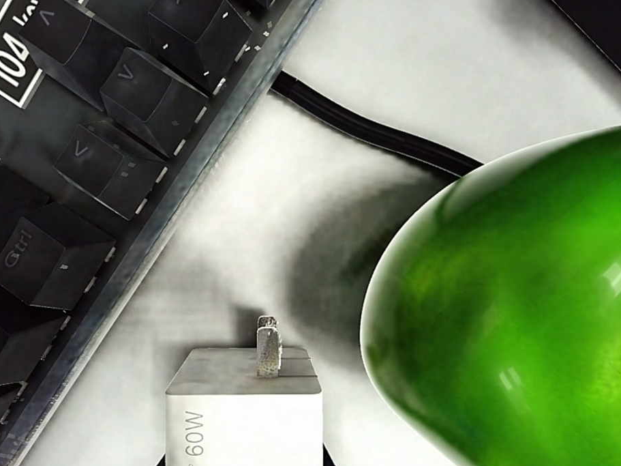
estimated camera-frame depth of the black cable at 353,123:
0.102m.
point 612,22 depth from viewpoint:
0.114m.
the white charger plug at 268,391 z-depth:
0.074m.
